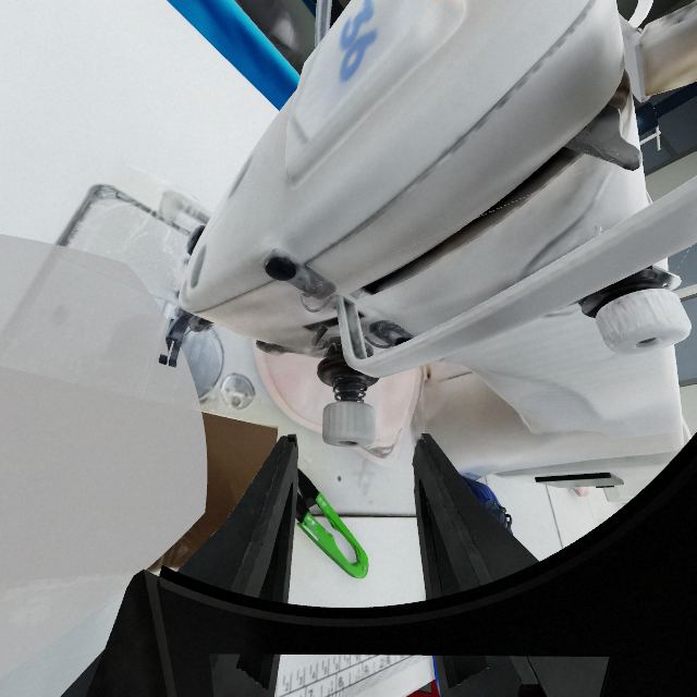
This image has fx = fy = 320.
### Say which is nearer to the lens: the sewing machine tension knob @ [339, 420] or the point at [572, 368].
The sewing machine tension knob @ [339, 420]

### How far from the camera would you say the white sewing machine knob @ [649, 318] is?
About 65 millimeters

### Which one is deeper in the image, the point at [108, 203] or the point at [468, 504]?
The point at [108, 203]

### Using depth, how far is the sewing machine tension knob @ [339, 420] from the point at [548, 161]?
About 87 millimeters

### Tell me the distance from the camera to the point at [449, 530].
About 73 millimeters

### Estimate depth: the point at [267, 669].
About 80 millimeters

